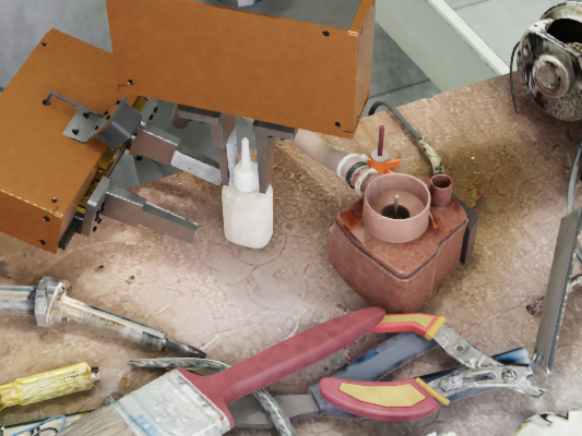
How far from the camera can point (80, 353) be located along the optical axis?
2.602ft

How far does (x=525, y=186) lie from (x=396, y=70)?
4.402 feet

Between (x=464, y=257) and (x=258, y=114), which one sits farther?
(x=464, y=257)

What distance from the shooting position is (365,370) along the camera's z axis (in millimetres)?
767

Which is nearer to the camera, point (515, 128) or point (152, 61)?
point (152, 61)

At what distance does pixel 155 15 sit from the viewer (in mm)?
711

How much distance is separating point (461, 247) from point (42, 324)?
0.952ft

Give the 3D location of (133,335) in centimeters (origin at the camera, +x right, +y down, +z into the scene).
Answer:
(-10.3, 7.7, 78.7)

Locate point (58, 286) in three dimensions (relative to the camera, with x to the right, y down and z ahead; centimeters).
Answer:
(-15.3, 4.5, 78.7)

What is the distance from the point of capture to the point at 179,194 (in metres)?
0.892

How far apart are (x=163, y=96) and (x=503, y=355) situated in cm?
27.4

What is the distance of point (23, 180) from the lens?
792 mm

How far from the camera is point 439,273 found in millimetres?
824

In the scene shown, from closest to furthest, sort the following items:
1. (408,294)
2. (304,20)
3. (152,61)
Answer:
1. (304,20)
2. (152,61)
3. (408,294)

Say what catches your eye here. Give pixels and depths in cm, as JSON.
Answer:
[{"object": "white nozzle bottle", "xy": [251, 206], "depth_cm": 82.1}, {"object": "brown water pump", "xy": [426, 246], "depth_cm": 78.8}, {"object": "yellow screwdriver", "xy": [49, 386], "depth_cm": 75.8}, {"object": "paint brush", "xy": [165, 411], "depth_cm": 71.3}, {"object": "pliers", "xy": [208, 364], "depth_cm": 76.5}]

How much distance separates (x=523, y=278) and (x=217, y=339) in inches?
8.63

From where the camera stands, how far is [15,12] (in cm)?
118.8

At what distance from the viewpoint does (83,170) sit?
0.810 metres
